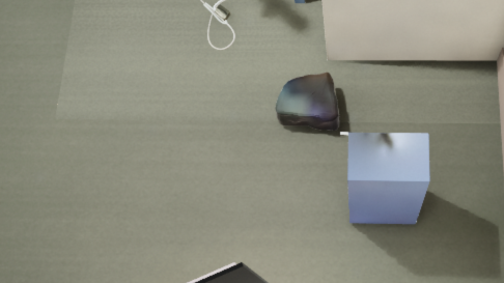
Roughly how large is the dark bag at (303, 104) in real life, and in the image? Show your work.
True span ~ 23.4 cm
Edges: (274, 109), (336, 100)
Span in the image = sqrt((336 - 274)**2 + (109 - 100)**2) = 63 px
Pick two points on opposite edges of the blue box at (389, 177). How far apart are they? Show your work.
True span ~ 24.4 cm
Edges: (347, 177), (430, 177)
Span in the image = 430 - 347 = 83 px
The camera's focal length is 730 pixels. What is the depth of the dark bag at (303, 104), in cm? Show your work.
Distance from the camera = focal length * true span / span in the image = 730 * 23.4 / 63 = 271.1 cm
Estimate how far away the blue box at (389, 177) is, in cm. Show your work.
Distance from the camera = focal length * true span / span in the image = 730 * 24.4 / 83 = 214.6 cm
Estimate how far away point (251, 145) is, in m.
2.831
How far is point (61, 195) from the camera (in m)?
2.794
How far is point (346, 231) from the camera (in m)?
2.695
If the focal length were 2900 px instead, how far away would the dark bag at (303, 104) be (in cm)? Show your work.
Distance from the camera = focal length * true span / span in the image = 2900 * 23.4 / 63 = 1077.1 cm
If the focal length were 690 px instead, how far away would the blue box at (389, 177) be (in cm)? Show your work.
Distance from the camera = focal length * true span / span in the image = 690 * 24.4 / 83 = 202.8 cm
